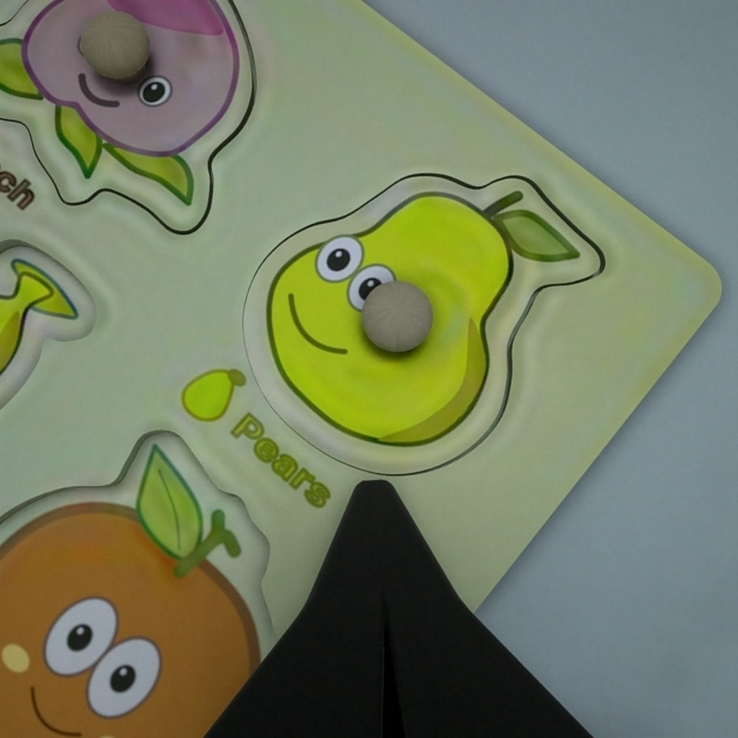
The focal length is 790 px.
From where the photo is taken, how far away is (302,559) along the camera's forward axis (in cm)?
13.1

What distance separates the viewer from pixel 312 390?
0.450 feet

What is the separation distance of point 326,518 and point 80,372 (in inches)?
1.97

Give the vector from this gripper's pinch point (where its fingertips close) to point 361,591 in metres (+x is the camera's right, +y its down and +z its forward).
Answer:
(-0.001, 0.001, -0.035)

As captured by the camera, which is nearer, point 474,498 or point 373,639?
point 373,639

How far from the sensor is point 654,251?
14.3cm

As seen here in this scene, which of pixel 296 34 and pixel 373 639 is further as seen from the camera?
pixel 296 34

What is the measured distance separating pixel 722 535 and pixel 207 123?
120 mm

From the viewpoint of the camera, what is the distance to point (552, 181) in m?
0.146

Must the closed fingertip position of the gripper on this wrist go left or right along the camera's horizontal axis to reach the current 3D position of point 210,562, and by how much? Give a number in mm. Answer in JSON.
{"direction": "left", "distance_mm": 28}

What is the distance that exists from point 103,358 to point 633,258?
0.317ft

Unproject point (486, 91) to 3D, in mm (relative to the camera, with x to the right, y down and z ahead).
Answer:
(24, -56, 158)

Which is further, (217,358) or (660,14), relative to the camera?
(660,14)

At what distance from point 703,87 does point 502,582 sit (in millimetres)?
106

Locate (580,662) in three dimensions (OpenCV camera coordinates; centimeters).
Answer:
(3.6, 5.0, 13.5)

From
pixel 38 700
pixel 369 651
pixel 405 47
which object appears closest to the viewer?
pixel 369 651

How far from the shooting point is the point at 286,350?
139 millimetres

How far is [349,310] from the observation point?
14.0cm

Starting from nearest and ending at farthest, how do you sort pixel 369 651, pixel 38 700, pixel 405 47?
pixel 369 651 → pixel 38 700 → pixel 405 47

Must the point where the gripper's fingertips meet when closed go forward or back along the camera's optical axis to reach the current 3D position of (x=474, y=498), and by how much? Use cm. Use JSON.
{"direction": "forward", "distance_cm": 2.1}

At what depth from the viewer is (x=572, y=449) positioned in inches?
5.33

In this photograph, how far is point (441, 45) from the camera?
0.526 ft

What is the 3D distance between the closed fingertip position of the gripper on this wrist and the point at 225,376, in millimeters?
41

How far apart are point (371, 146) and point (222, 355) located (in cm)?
4.8

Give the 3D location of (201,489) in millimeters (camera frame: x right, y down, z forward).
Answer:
(-29, 21, 137)

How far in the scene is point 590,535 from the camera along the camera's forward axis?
0.459 feet

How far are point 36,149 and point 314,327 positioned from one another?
6.2 centimetres
